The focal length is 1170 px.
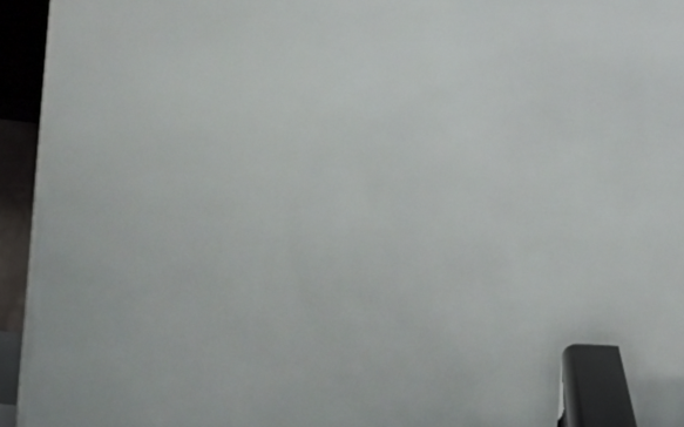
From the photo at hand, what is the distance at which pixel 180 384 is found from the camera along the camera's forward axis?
0.19m

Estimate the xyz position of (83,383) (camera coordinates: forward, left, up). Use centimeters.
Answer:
(19.2, 4.0, -2.7)

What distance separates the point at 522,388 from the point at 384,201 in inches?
1.44

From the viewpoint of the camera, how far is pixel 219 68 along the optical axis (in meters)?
0.19

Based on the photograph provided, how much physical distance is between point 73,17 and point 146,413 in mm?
63

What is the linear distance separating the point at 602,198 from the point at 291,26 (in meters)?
0.06

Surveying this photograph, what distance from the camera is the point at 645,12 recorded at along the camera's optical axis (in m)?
0.18

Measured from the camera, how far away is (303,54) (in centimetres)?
18.6

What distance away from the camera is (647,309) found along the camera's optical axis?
0.18 m

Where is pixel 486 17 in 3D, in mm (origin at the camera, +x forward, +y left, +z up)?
(182, -22, 31)

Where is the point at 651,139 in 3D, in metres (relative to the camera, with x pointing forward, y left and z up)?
(0.178, -0.048, 0.012)

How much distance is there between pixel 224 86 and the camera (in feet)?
0.62

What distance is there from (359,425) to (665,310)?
0.169ft

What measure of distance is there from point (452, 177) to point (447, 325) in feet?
0.08

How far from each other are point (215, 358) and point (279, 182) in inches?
1.17

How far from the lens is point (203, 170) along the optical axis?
0.619 feet

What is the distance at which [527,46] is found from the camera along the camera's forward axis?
0.593 feet

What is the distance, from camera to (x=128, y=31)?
7.48 inches
